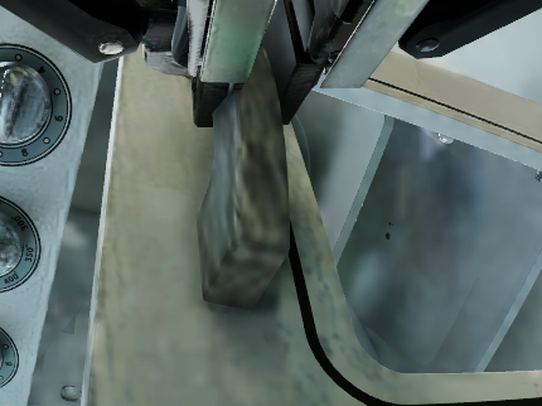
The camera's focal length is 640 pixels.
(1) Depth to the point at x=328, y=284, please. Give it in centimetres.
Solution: Roughly 14.8 centimetres.
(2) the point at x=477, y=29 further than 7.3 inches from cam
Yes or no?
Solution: No
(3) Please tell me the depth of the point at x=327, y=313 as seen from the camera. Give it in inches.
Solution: 5.5 inches from the camera.
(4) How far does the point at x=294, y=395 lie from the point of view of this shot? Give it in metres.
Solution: The depth is 0.118 metres.
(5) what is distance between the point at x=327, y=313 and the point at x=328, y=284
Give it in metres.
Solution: Looks like 0.010 metres.
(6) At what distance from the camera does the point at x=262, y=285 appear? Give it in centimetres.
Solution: It's 12.7 centimetres away.
